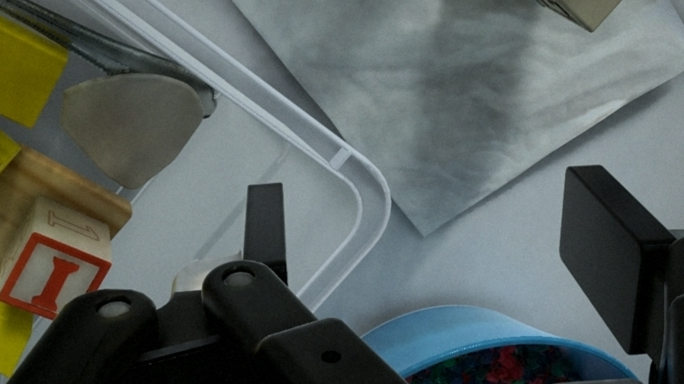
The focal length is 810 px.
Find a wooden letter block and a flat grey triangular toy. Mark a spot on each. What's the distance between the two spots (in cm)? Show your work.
Wooden letter block: pixel (38, 251), depth ≈ 27.9 cm
Flat grey triangular toy: pixel (94, 114), depth ≈ 29.3 cm
Gap across the image ≈ 5.1 cm
Depth gap = 29.3 - 27.9 = 1.4 cm
Distance = sqrt(gap across the image^2 + depth gap^2) = sqrt(5.1^2 + 1.4^2) = 5.3 cm
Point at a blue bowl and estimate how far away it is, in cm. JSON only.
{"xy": [405, 346], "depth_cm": 33.5}
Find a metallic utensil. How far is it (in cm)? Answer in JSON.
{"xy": [62, 30], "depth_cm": 27.5}
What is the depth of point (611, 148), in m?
0.363
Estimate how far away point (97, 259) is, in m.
0.284
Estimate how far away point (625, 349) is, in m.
0.140
